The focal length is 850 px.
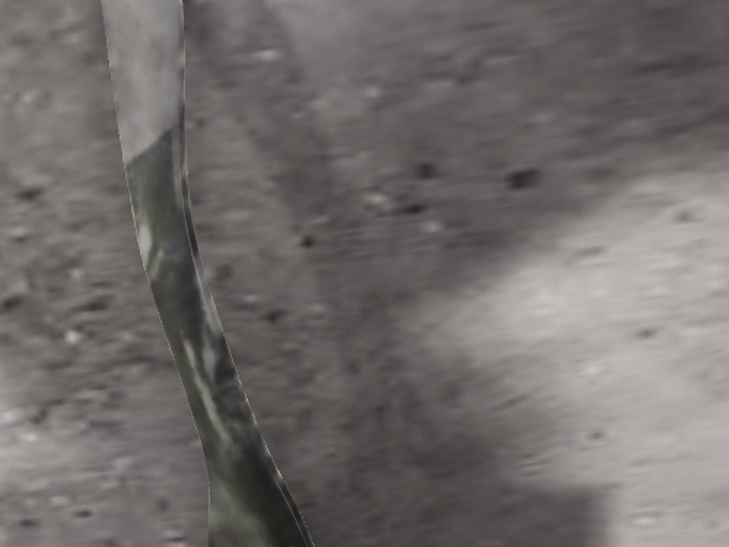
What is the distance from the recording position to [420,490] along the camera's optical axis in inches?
7.80

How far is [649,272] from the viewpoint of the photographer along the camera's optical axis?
0.187 meters

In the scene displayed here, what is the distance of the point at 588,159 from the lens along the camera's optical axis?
180mm

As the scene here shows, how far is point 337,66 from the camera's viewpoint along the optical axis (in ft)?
0.566

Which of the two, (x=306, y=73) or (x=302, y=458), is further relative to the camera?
(x=302, y=458)

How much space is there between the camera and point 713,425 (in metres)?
0.197

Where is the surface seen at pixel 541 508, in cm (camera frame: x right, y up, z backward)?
(4.1, -5.4, -20.1)

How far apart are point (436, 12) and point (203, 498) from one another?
4.69 inches

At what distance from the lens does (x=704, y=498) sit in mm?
202

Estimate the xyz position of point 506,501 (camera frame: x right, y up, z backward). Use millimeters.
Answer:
(33, -53, -200)

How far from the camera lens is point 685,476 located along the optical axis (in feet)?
0.657

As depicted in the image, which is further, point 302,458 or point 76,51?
point 302,458

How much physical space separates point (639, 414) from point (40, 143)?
5.65 inches

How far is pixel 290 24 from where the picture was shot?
17.0 centimetres

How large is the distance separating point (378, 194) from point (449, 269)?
0.023m

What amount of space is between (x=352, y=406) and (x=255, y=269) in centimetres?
3.8

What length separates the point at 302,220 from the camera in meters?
0.181

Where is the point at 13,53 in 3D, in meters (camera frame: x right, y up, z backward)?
(-0.071, 0.045, -0.169)

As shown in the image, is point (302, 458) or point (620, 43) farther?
point (302, 458)

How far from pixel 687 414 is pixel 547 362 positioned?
0.114 feet
